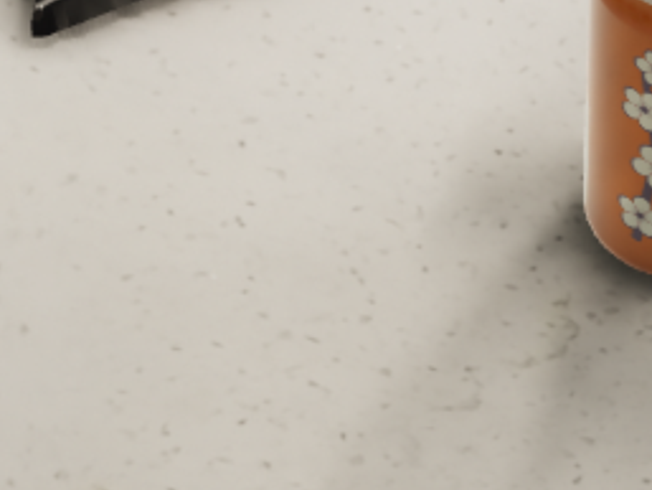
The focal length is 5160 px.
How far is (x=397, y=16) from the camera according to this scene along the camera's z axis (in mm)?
1440

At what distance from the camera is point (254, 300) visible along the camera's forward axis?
1.370m

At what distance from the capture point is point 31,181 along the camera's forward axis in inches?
55.12

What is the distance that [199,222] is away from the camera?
54.68 inches

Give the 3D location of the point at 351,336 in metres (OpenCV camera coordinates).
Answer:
(0.007, 0.024, 1.361)

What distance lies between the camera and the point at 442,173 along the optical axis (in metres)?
1.399

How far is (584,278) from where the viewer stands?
1373mm

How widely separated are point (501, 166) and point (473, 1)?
64 mm

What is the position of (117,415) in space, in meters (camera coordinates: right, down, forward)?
(-0.054, 0.044, 1.344)

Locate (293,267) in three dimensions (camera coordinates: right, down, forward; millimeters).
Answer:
(-9, 6, 1377)

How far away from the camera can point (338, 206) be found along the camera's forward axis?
54.80 inches

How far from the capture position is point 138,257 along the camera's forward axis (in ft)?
4.529

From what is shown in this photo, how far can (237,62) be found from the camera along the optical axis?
56.26 inches

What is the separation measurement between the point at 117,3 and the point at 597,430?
199 mm

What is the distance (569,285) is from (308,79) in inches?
4.08
